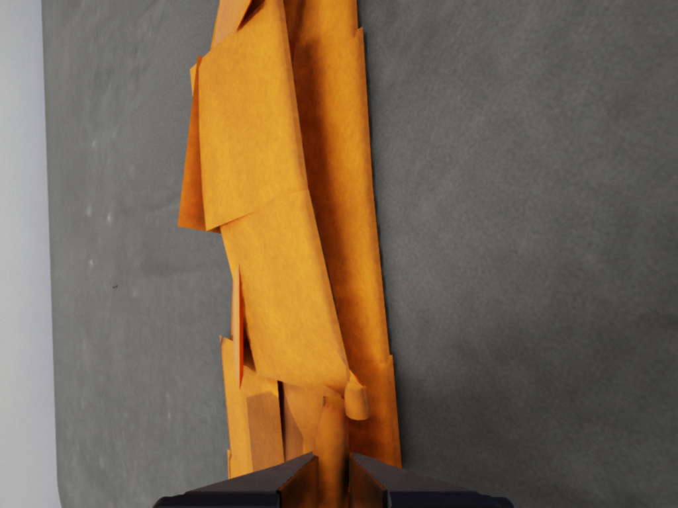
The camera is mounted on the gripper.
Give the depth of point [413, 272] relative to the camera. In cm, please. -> 19.7
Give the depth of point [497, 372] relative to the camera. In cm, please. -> 17.0
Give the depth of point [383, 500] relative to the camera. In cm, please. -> 10.7
